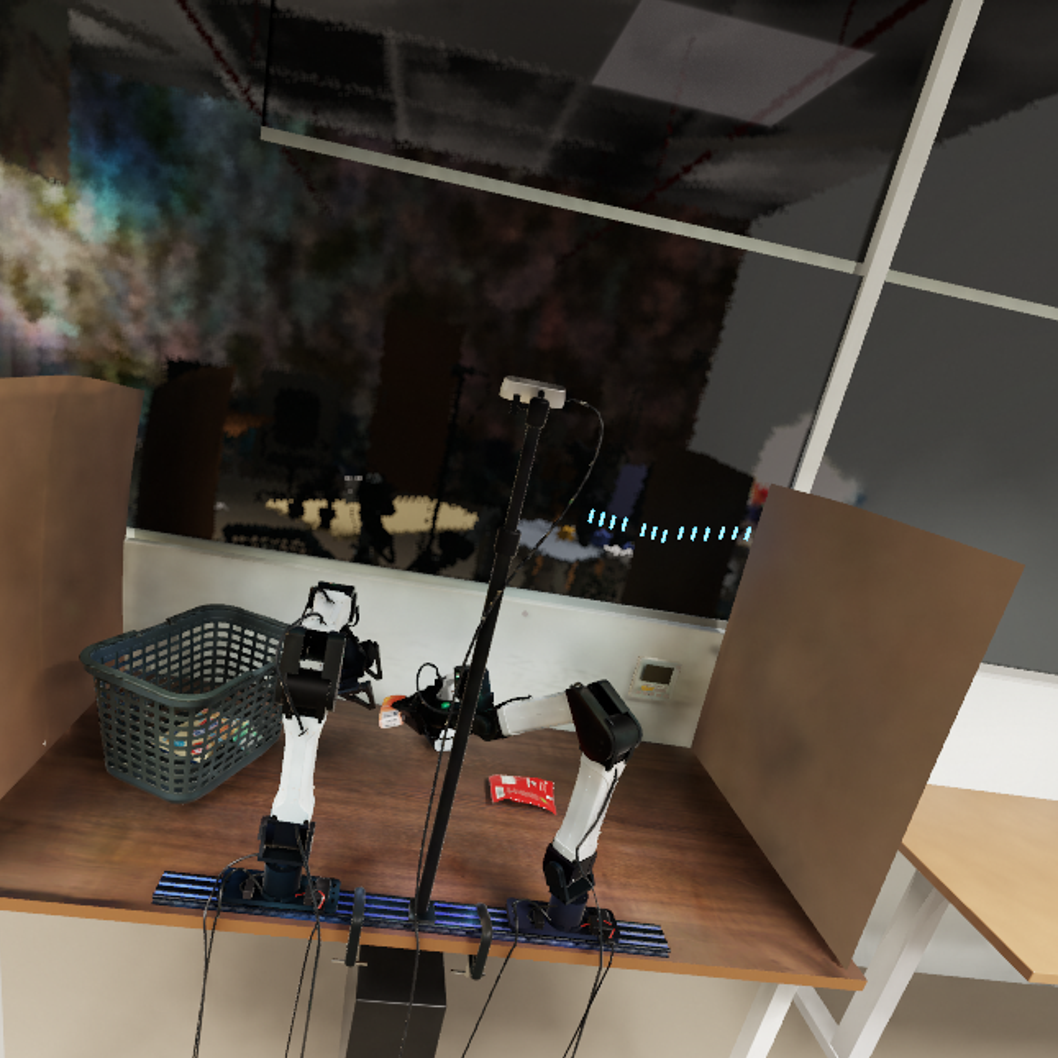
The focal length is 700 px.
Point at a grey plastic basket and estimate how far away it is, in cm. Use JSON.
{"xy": [169, 786], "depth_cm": 134.0}
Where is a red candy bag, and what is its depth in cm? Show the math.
Location: (525, 791)
Endpoints: (490, 784), (554, 798)
Size in pixels = √((554 - 490)² + (798 - 784)²) = 66 px
True size ≈ 15.8 cm
Distance from the camera = focal length · true size / size in pixels = 700 · 15.8 / 66 = 167.6 cm
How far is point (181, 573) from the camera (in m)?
1.775
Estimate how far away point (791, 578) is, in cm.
162.7
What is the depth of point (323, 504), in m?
1.773
